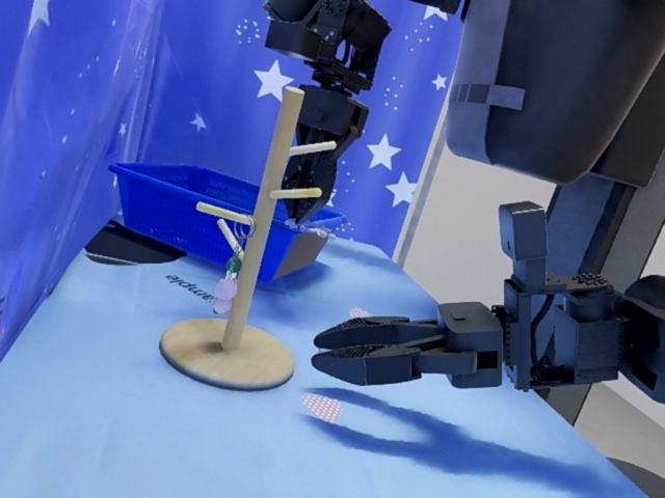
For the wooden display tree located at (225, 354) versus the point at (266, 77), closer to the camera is the wooden display tree located at (225, 354).
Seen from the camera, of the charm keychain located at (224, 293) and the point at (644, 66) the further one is the point at (644, 66).
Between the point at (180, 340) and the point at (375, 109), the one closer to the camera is the point at (180, 340).
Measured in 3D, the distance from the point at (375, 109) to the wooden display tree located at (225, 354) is 84.4cm.
